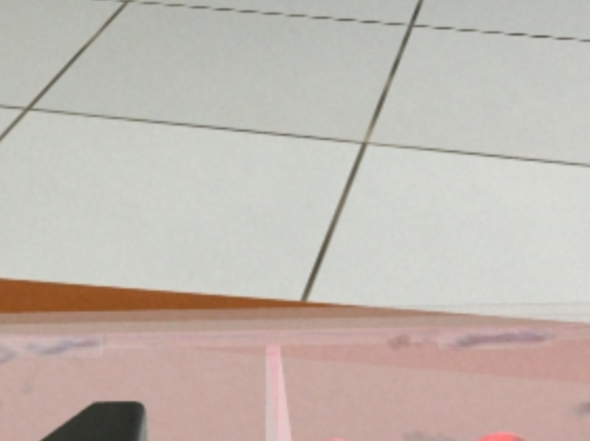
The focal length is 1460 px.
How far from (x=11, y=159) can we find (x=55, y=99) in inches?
5.19

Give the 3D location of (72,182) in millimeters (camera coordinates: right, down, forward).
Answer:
(-178, -30, 1163)

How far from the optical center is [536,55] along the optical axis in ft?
4.724

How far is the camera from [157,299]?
315mm

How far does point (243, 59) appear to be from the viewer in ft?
4.637

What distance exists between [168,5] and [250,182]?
0.439 m

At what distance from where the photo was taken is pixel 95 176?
1.174 m

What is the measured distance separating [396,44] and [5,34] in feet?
1.279

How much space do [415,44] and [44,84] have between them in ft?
1.215

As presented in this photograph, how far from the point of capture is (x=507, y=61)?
142.3 centimetres

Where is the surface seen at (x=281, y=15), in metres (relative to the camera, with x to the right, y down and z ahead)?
(-0.014, -0.212, 1.528)

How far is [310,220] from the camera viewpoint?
111.4cm

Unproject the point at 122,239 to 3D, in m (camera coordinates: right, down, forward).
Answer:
(-0.128, 0.014, 1.080)

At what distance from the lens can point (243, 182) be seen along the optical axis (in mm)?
1170

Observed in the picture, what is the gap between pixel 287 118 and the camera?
1.289m

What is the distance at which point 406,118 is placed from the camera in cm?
129.4
